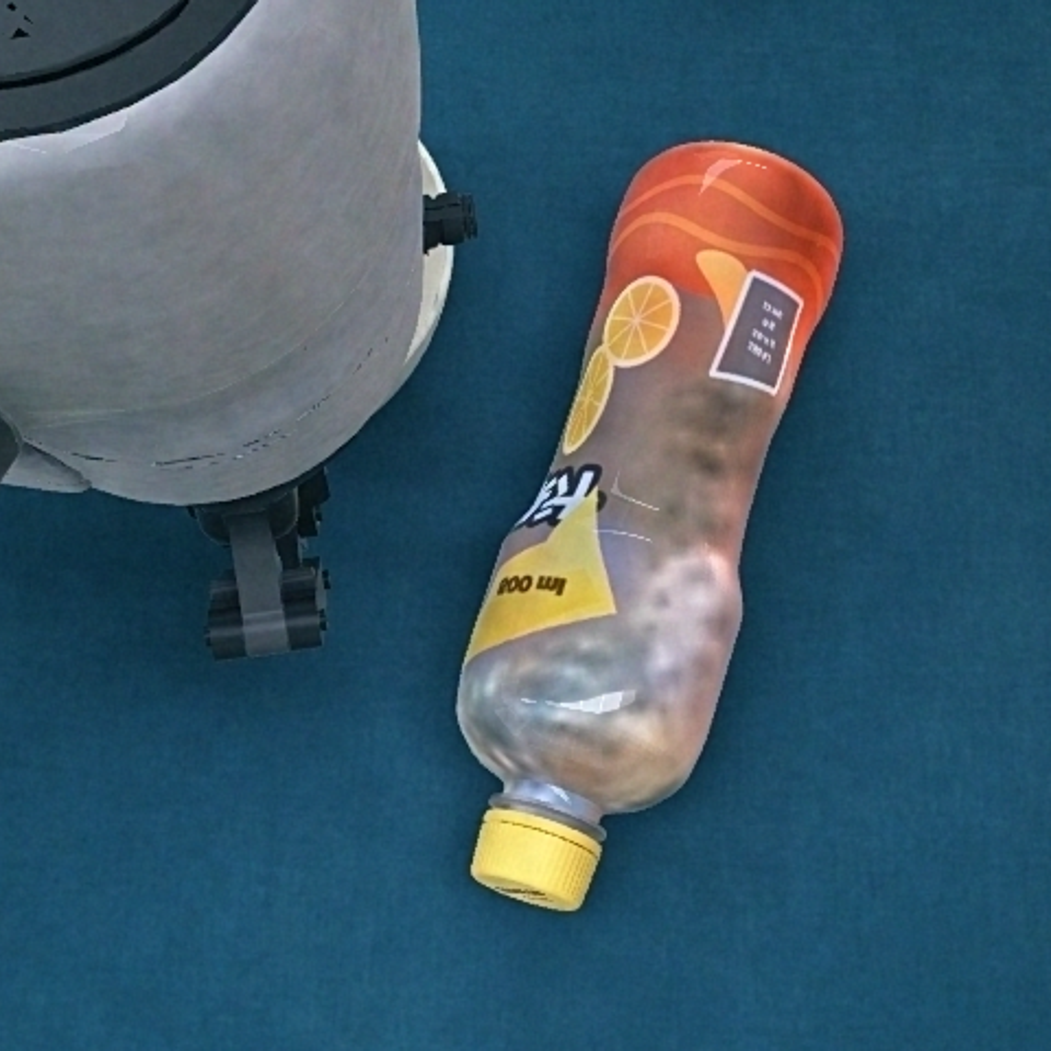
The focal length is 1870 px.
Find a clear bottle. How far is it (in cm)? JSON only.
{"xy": [585, 620], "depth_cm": 47.4}
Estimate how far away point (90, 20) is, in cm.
17.5
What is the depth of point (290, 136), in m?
0.198
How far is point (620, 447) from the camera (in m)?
0.499
